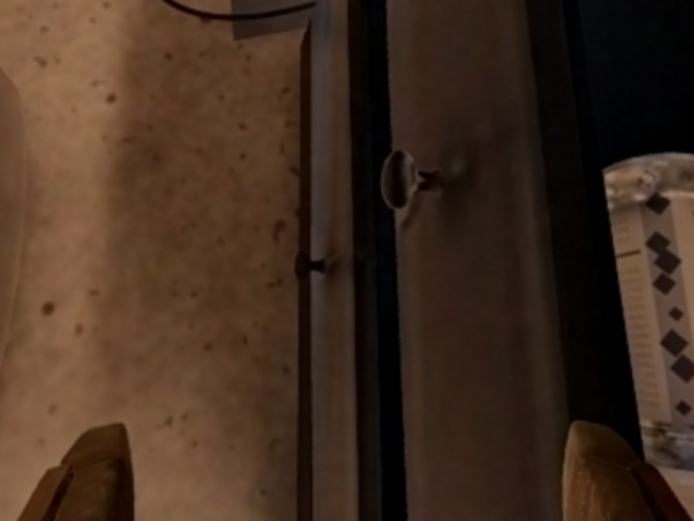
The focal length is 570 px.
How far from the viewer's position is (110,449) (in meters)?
0.125

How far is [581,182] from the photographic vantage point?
0.201 metres

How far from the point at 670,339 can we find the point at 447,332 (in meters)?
0.101

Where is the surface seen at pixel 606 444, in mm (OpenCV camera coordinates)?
(57, 39, 132)

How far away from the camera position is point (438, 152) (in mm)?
279

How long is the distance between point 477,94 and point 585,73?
43mm

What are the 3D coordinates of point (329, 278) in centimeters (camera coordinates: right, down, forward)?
(-1.6, 1.2, 49.8)

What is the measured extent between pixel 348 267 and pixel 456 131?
19.8cm

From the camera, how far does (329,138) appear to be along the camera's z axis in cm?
51.5

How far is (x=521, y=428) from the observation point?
209 mm

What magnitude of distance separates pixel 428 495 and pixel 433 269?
0.349ft

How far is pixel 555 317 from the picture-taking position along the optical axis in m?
0.191

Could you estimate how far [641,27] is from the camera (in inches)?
14.65

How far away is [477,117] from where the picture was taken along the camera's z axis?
0.794 ft

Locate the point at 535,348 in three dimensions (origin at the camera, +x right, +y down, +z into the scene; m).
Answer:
(0.064, 0.029, 0.201)

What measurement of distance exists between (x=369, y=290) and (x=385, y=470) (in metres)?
0.127

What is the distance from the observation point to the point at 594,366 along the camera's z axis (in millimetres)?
190

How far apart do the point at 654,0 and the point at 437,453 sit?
0.331 metres
